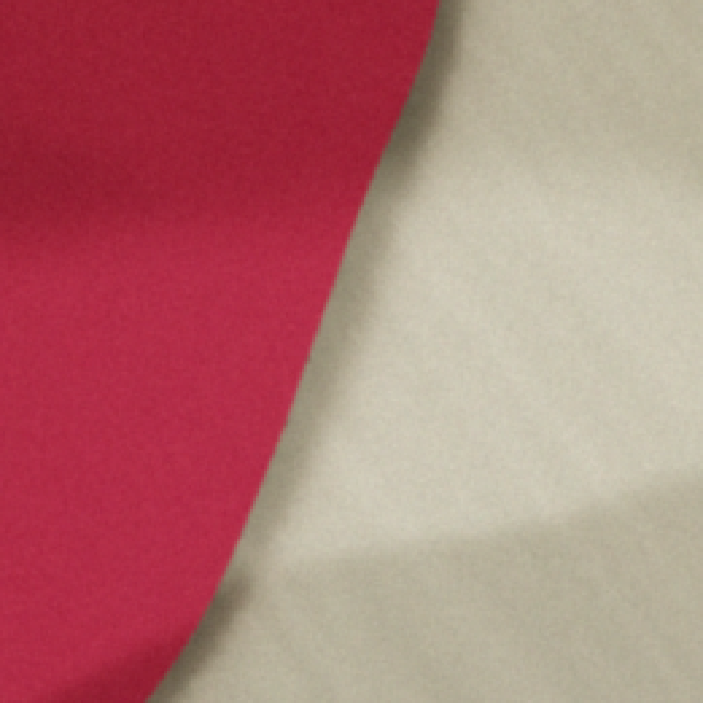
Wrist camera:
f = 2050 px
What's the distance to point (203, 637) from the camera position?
about 14.0 cm
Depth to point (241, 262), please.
about 13.4 cm
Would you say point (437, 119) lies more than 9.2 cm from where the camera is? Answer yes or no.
yes
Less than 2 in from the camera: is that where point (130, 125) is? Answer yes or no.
no
